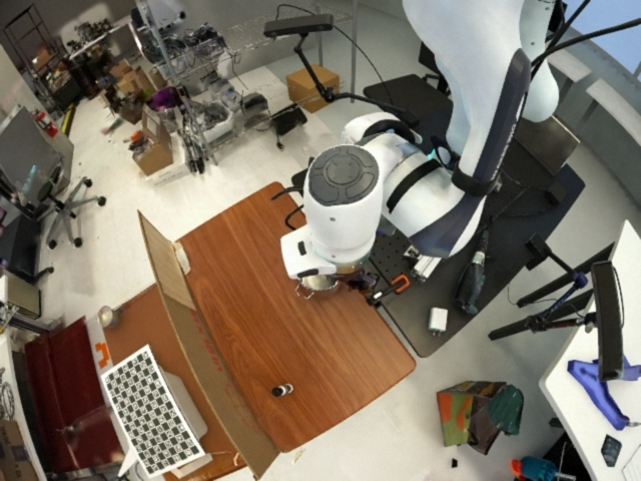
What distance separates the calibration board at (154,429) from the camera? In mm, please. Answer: 481 millimeters
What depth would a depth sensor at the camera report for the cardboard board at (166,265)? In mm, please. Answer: 582 millimeters
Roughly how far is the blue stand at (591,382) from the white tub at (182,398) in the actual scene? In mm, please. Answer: 1014 millimeters
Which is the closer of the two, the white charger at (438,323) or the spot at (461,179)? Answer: the spot at (461,179)
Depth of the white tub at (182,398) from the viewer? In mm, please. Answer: 576 millimeters
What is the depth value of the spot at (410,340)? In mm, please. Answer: 578 millimeters
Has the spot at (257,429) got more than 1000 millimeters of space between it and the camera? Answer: no
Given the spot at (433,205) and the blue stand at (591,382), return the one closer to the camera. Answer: the spot at (433,205)
